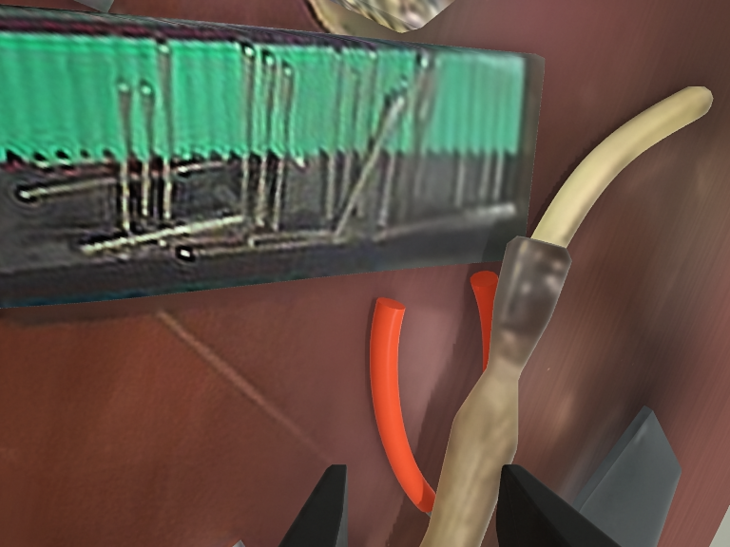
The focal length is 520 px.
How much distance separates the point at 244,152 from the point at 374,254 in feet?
0.154

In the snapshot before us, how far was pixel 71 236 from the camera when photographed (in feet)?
0.386

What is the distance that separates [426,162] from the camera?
149 millimetres

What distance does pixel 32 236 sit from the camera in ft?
0.376

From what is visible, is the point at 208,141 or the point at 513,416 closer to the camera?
the point at 208,141

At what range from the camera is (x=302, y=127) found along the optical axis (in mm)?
132

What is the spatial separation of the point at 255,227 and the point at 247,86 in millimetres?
35

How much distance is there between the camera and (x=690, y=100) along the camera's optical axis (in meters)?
0.177

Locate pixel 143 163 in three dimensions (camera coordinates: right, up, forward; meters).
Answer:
(-0.052, 0.025, 0.120)

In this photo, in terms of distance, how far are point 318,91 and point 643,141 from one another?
0.368ft

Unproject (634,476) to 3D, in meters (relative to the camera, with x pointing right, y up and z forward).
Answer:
(0.124, -0.093, 0.236)

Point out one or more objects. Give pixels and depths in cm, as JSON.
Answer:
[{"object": "green bur holder tray", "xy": [256, 151], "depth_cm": 12.9}, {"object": "orange handled pliers", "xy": [382, 358], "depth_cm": 15.8}, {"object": "curved cream rod", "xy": [595, 176], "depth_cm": 16.9}]

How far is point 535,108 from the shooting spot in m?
0.158

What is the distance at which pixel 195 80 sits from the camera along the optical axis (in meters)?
0.119

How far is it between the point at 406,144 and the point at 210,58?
0.182ft

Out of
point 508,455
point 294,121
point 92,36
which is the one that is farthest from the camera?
point 508,455

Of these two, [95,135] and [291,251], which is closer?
[95,135]

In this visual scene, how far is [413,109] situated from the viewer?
142mm
